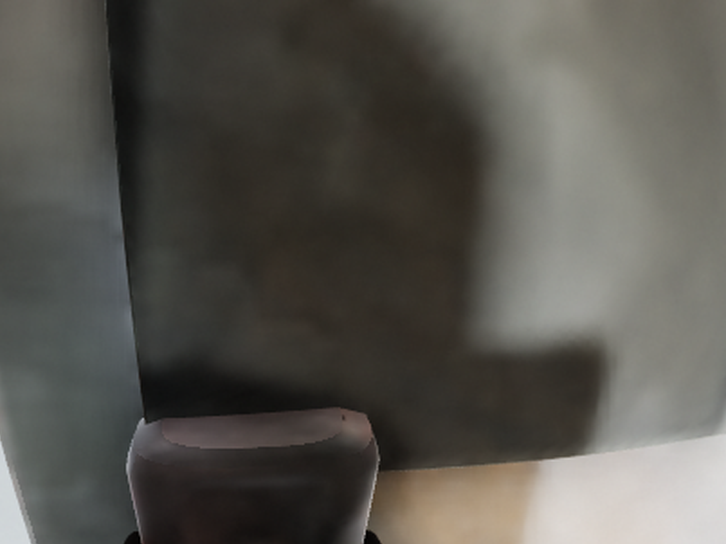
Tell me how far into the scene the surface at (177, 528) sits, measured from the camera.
Around 8.2 cm
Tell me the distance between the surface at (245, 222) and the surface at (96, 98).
Around 3.2 cm
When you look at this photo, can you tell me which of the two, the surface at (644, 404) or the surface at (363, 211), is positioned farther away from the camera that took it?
The surface at (644, 404)
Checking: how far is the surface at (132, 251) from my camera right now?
Around 8.0 cm
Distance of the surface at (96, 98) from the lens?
Around 9.0 cm
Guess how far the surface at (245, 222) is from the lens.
Around 8.1 cm
